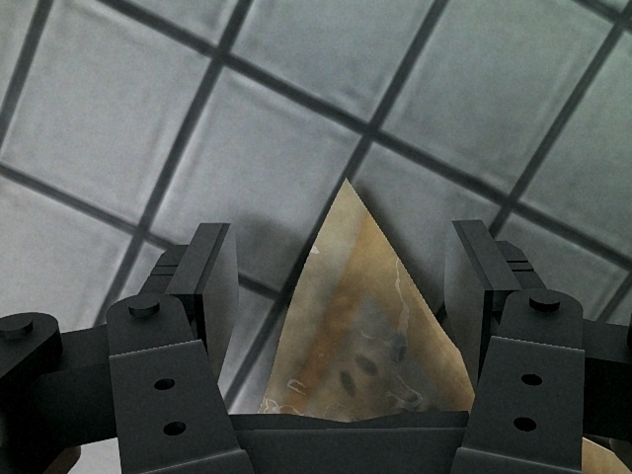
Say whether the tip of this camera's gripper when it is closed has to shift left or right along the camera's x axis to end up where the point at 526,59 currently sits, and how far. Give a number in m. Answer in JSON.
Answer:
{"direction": "right", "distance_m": 0.042}

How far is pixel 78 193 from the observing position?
17.1cm

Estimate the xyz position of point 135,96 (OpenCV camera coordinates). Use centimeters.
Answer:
(-4.1, -3.2, 16.3)

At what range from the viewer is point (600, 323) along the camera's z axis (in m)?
0.116

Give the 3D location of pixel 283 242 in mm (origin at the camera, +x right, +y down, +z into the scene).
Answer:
(-8, 1, 174)

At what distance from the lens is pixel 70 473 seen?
0.199m

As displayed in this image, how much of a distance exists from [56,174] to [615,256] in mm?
137

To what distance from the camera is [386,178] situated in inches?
6.62

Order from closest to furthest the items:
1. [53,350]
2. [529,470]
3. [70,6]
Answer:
1. [529,470]
2. [53,350]
3. [70,6]

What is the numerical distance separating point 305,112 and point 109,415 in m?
0.082

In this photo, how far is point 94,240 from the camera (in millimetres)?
175

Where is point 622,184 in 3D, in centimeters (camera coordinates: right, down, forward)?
(7.4, -1.3, 16.7)

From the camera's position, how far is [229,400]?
190mm

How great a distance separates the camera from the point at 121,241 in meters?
0.175

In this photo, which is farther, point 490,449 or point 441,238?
point 441,238

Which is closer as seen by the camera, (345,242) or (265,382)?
(345,242)

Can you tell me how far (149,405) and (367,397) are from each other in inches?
3.65

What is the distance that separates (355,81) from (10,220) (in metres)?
0.089

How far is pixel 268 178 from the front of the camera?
16.9 cm

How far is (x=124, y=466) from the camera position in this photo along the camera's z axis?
7.2cm

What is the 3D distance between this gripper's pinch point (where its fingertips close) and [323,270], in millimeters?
11

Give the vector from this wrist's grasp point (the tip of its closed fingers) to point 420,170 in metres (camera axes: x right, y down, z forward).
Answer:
(0.019, -0.023, 0.012)

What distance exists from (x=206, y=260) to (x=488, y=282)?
0.052 m

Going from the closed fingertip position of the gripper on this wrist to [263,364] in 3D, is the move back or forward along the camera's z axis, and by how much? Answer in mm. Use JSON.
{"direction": "forward", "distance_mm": 31}

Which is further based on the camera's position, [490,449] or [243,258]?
[243,258]

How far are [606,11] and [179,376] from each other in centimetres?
12.5

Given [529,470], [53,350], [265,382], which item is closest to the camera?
[529,470]
